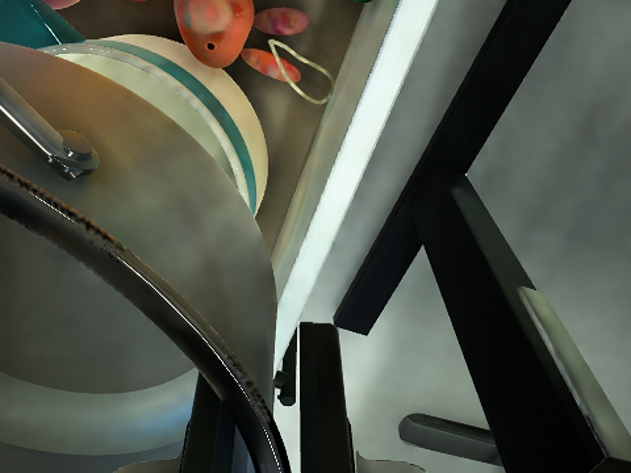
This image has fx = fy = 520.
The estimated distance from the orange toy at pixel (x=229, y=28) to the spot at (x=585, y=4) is 654 millimeters.
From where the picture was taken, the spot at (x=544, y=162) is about 807 millimeters away.
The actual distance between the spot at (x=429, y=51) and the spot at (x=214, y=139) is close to 538 millimeters.
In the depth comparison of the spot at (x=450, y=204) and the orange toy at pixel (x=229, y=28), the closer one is the orange toy at pixel (x=229, y=28).
